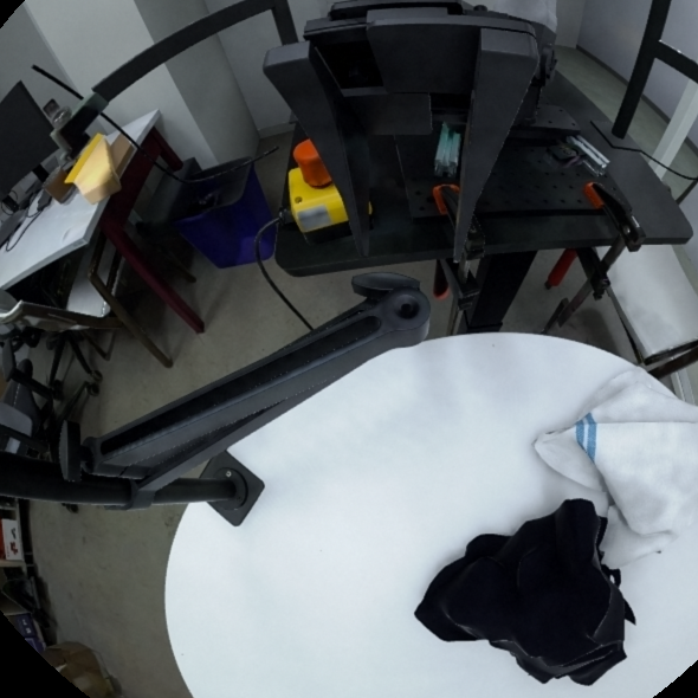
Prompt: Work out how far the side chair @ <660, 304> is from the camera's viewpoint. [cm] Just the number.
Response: 61.2

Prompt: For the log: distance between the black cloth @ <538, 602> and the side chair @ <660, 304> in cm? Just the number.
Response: 91.4

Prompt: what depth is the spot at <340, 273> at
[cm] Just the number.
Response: 129.9

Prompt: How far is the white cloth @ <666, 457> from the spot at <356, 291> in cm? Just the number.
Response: 37.2

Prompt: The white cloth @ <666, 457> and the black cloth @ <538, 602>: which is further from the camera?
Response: white cloth

